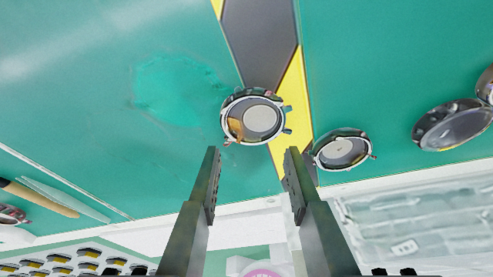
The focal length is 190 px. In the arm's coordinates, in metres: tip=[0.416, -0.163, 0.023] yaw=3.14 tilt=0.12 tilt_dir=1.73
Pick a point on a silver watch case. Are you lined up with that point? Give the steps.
Silver watch case: pixel (259, 122)
Spot straight below the gripper: (250, 117)
Gap right in the picture ≈ 0.007 m
Gap up in the picture ≈ -0.005 m
Picture right, in the arm's axes = (cos(yaw), sin(yaw)) = (cos(3.14), sin(3.14)) = (-1.000, 0.002)
Picture up, in the arm's axes = (-sin(yaw), cos(yaw)) = (-0.002, -1.000)
Move = gap right × picture right + gap up × picture up = 0.007 × (-1.000, 0.002) + (-0.005) × (-0.002, -1.000) = (-0.007, 0.005) m
Target = tip + move = (0.416, -0.163) + (-0.007, 0.005) = (0.409, -0.158) m
Distance to move = √((-0.007)² + 0.005²) = 0.009 m
Lined up (within 0.02 m)? 0.009 < 0.02, so yes
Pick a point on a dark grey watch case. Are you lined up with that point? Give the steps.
Dark grey watch case: pixel (438, 126)
Spot straight below the gripper: (250, 117)
Gap right in the picture ≈ 0.139 m
Gap up in the picture ≈ -0.005 m
Picture right, in the arm's axes = (cos(yaw), sin(yaw)) = (cos(3.14), sin(3.14)) = (-1.000, 0.002)
Picture up, in the arm's axes = (-sin(yaw), cos(yaw)) = (-0.002, -1.000)
Move = gap right × picture right + gap up × picture up = 0.139 × (-1.000, 0.002) + (-0.005) × (-0.002, -1.000) = (-0.139, 0.005) m
Target = tip + move = (0.416, -0.163) + (-0.139, 0.005) = (0.277, -0.158) m
Distance to move = √((-0.139)² + 0.005²) = 0.139 m
Lined up (within 0.02 m)? 0.139 ≥ 0.02, so no
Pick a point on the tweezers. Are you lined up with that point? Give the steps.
Tweezers: pixel (51, 193)
Spot straight below the gripper: (250, 117)
Gap right in the picture ≈ -0.212 m
Gap up in the picture ≈ -0.096 m
Picture right, in the arm's axes = (cos(yaw), sin(yaw)) = (cos(3.14), sin(3.14)) = (-1.000, 0.002)
Picture up, in the arm's axes = (-sin(yaw), cos(yaw)) = (-0.002, -1.000)
Move = gap right × picture right + gap up × picture up = -0.212 × (-1.000, 0.002) + (-0.096) × (-0.002, -1.000) = (0.212, 0.096) m
Target = tip + move = (0.416, -0.163) + (0.212, 0.096) = (0.628, -0.067) m
Distance to move = √(0.212² + 0.096²) = 0.233 m
Lined up (within 0.02 m)? 0.233 ≥ 0.02, so no
